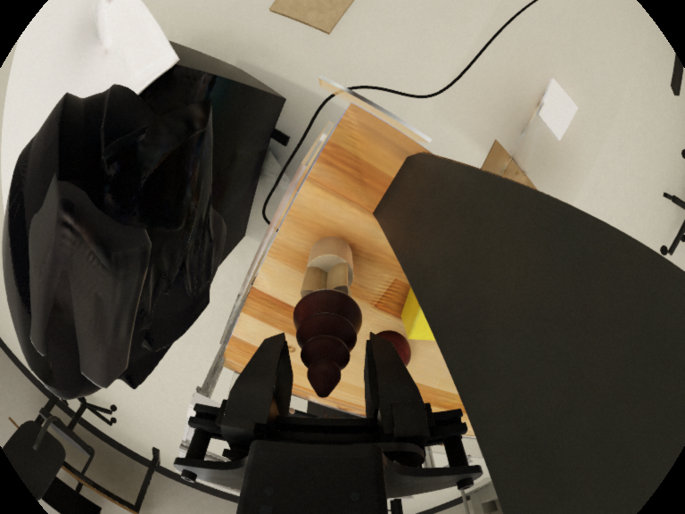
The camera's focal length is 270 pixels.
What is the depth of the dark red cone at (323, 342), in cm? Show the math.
Actual span: about 2.6 cm
Endpoints: (299, 347), (356, 337)
Span in pixels = sqrt((356 - 299)^2 + (347 - 337)^2) = 58 px
Depth = focal length * actual span / span in pixels = 270 * 2.6 / 58 = 12.1 cm
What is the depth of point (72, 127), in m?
0.106
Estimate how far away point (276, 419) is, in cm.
8.0
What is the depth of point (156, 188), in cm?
18.3
